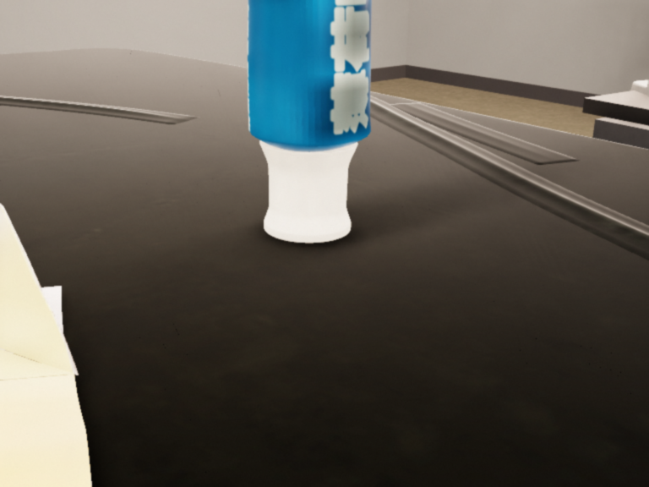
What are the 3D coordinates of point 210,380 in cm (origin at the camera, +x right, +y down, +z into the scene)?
(-2.3, 2.8, 17.0)

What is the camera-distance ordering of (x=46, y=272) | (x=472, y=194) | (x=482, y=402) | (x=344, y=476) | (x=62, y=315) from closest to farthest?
(x=344, y=476) → (x=482, y=402) → (x=62, y=315) → (x=46, y=272) → (x=472, y=194)

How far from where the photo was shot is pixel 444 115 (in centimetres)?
43.6

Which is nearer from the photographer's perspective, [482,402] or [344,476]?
[344,476]

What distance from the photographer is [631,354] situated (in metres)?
0.185

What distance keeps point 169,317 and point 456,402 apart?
72mm

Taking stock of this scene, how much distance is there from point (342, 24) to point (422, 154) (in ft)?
0.453

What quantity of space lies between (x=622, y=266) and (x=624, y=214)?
0.052 metres

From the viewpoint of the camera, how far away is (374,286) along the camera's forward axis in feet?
0.718

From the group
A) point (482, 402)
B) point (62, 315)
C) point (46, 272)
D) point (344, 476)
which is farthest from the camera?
point (46, 272)

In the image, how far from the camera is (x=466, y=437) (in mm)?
153

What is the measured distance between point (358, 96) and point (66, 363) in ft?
0.370

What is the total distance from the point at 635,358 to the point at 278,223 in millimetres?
109

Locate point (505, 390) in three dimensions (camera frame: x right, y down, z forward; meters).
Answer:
(0.037, 0.030, 0.169)

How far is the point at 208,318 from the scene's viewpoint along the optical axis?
0.650 ft

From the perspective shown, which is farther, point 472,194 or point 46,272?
point 472,194

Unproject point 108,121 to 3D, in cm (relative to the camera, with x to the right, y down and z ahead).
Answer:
(-10.4, -5.9, 40.6)

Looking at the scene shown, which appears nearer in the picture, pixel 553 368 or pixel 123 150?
pixel 553 368

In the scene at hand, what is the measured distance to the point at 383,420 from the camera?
157 mm

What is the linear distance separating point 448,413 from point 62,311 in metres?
0.096

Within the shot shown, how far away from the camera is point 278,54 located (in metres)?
0.226

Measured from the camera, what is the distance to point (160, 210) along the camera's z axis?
27.5 centimetres

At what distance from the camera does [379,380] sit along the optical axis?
172mm
